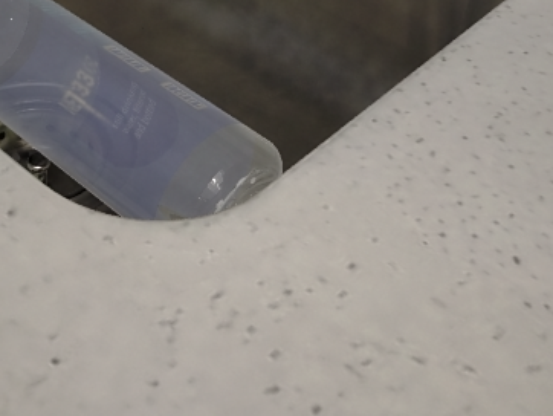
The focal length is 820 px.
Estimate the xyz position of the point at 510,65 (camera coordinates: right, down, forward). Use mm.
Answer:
(82, -51, 298)

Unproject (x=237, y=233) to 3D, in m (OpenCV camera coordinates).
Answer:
(-0.011, 0.007, 0.224)

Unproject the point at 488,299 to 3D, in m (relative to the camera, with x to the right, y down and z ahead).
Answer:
(0.054, 0.023, 0.222)

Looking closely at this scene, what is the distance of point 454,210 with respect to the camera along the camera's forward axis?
0.243 metres

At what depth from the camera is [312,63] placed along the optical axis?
0.509 metres

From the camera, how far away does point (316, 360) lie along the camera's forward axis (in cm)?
20.0

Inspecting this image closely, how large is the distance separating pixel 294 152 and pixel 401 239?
0.805 ft

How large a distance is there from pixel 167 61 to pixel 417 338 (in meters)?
0.345

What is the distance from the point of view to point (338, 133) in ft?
0.847

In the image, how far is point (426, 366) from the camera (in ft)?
0.671

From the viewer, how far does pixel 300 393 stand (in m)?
0.193

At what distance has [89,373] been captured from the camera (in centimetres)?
18.7

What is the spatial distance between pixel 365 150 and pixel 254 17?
0.293m

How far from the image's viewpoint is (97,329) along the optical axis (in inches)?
7.69

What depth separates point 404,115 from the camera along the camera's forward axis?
0.884 ft
